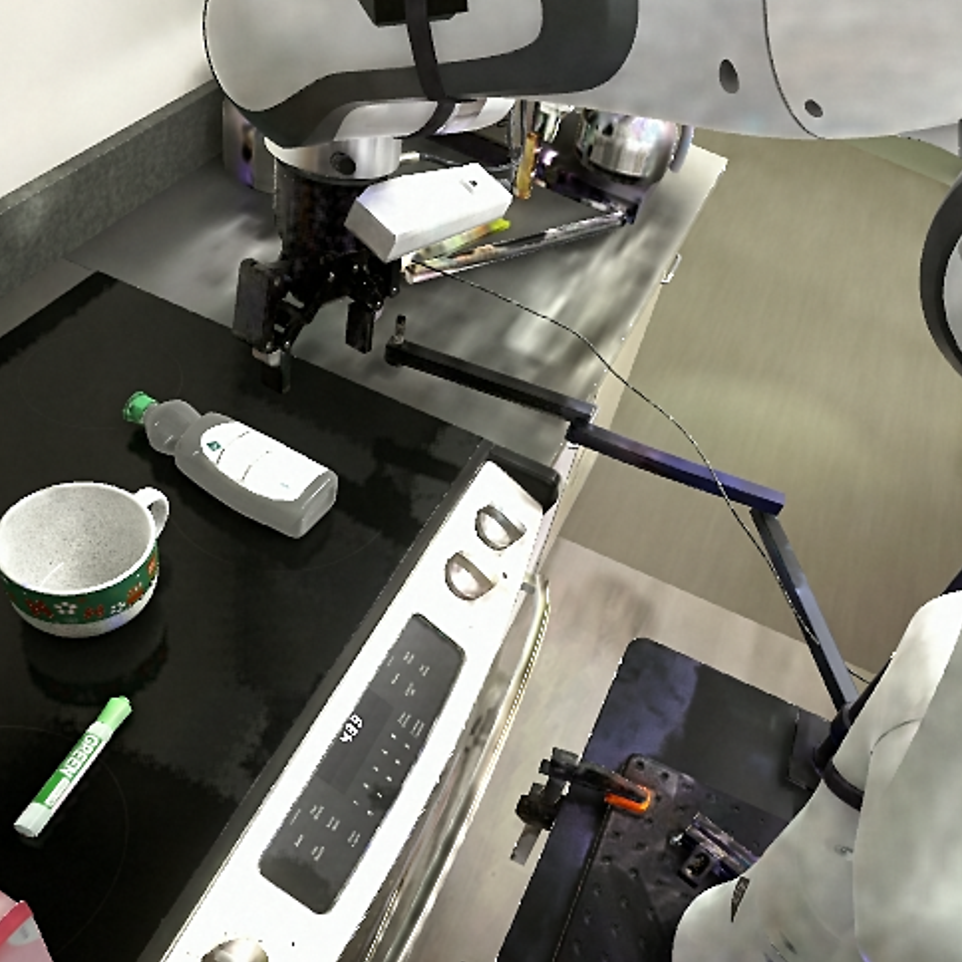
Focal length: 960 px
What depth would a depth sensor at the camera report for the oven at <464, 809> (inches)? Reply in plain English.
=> About 38.9 inches.
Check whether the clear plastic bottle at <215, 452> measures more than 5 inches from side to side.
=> no
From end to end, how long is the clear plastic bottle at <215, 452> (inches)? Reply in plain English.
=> Somewhere around 8.0 inches.
